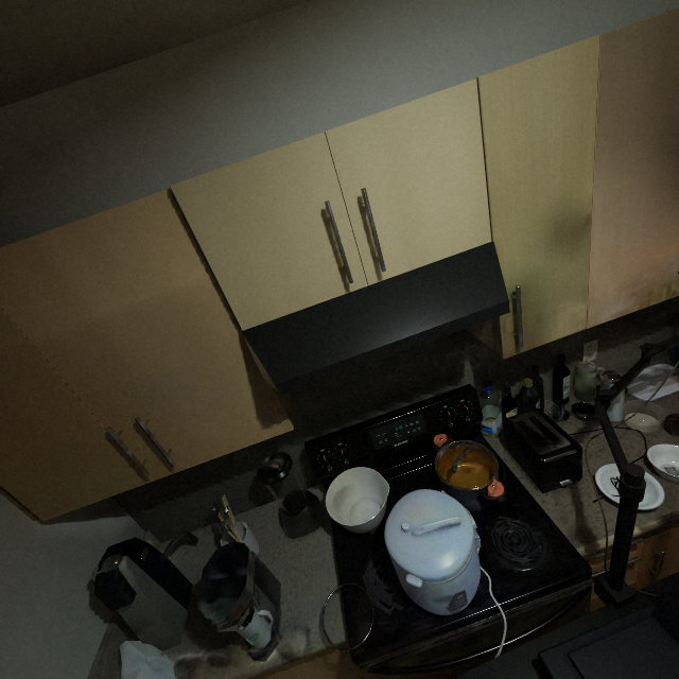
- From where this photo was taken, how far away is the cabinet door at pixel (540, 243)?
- roughly 903 mm
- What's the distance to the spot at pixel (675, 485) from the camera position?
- roughly 1109 mm
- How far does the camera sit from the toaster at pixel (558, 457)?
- roughly 1143 mm
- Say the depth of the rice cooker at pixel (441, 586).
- roughly 857 mm
